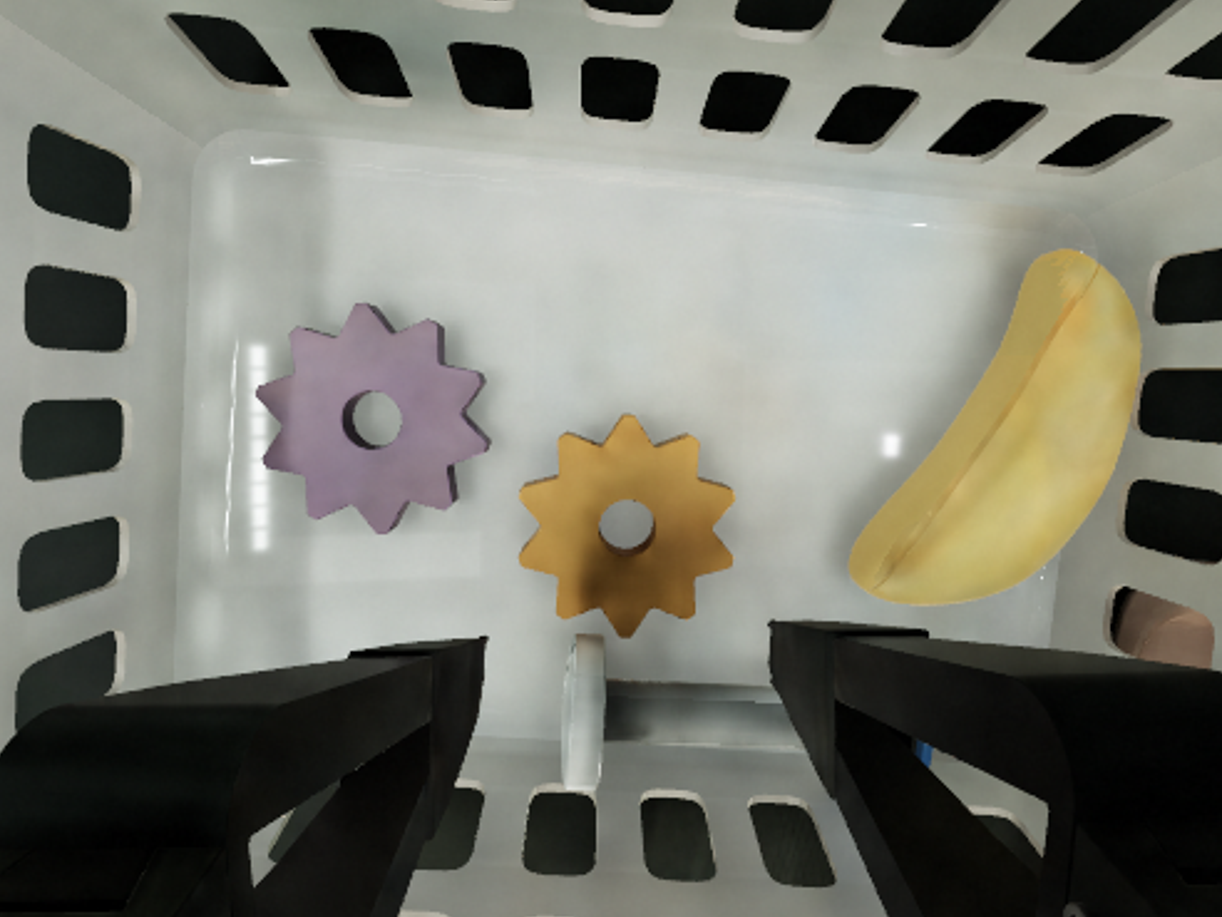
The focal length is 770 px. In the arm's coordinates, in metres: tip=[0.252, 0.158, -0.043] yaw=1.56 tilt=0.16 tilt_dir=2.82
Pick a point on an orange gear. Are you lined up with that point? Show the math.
Orange gear: pixel (550, 503)
Going straight down, the gripper lands at: (625, 581)
Gap right in the image ~ -0.018 m
Gap up in the image ~ 0.019 m
Image right, in the arm's axes = (cos(yaw), sin(yaw)) = (cos(1.56), sin(1.56)) = (0.011, 1.000)
Image up, in the arm's axes = (-sin(yaw), cos(yaw)) = (-1.000, 0.011)
Move = gap right * image right + gap up * image up = -0.018 * (0.011, 1.000) + 0.019 * (-1.000, 0.011) = (-0.019, -0.018) m
New position = tip + move = (0.252, 0.158) + (-0.019, -0.018) = (0.233, 0.140) m
Distance to move = sqrt((-0.019)**2 + (-0.018)**2) = 0.026 m
Lined up (within 0.02 m)? 0.026 >= 0.02, so no
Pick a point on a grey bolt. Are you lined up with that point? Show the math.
Grey bolt: pixel (756, 716)
Going straight down, the gripper lands at: (625, 581)
Gap right in the image ~ 0.029 m
Gap up in the image ~ -0.029 m
Image right, in the arm's axes = (cos(yaw), sin(yaw)) = (cos(1.56), sin(1.56)) = (0.011, 1.000)
Image up, in the arm's axes = (-sin(yaw), cos(yaw)) = (-1.000, 0.011)
Move = gap right * image right + gap up * image up = 0.029 * (0.011, 1.000) + (-0.029) * (-1.000, 0.011) = (0.029, 0.029) m
New position = tip + move = (0.252, 0.158) + (0.029, 0.029) = (0.281, 0.187) m
Distance to move = sqrt(0.029**2 + 0.029**2) = 0.041 m
Lined up (within 0.02 m)? 0.041 >= 0.02, so no
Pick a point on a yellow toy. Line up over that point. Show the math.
Yellow toy: pixel (997, 530)
Going straight down, the gripper lands at: (625, 581)
Gap right in the image ~ 0.081 m
Gap up in the image ~ 0.015 m
Image right, in the arm's axes = (cos(yaw), sin(yaw)) = (cos(1.56), sin(1.56)) = (0.011, 1.000)
Image up, in the arm's axes = (-sin(yaw), cos(yaw)) = (-1.000, 0.011)
Move = gap right * image right + gap up * image up = 0.081 * (0.011, 1.000) + 0.015 * (-1.000, 0.011) = (-0.014, 0.081) m
New position = tip + move = (0.252, 0.158) + (-0.014, 0.081) = (0.238, 0.239) m
Distance to move = sqrt((-0.014)**2 + 0.081**2) = 0.082 m
Lined up before the move (within 0.02 m)? 0.082 >= 0.02, so no
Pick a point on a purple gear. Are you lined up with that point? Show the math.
Purple gear: pixel (299, 406)
Going straight down, the gripper lands at: (625, 581)
Gap right in the image ~ -0.075 m
Gap up in the image ~ 0.042 m
Image right, in the arm's axes = (cos(yaw), sin(yaw)) = (cos(1.56), sin(1.56)) = (0.011, 1.000)
Image up, in the arm's axes = (-sin(yaw), cos(yaw)) = (-1.000, 0.011)
Move = gap right * image right + gap up * image up = -0.075 * (0.011, 1.000) + 0.042 * (-1.000, 0.011) = (-0.043, -0.075) m
New position = tip + move = (0.252, 0.158) + (-0.043, -0.075) = (0.209, 0.083) m
Distance to move = sqrt((-0.043)**2 + (-0.075)**2) = 0.086 m
Lined up (within 0.02 m)? 0.086 >= 0.02, so no
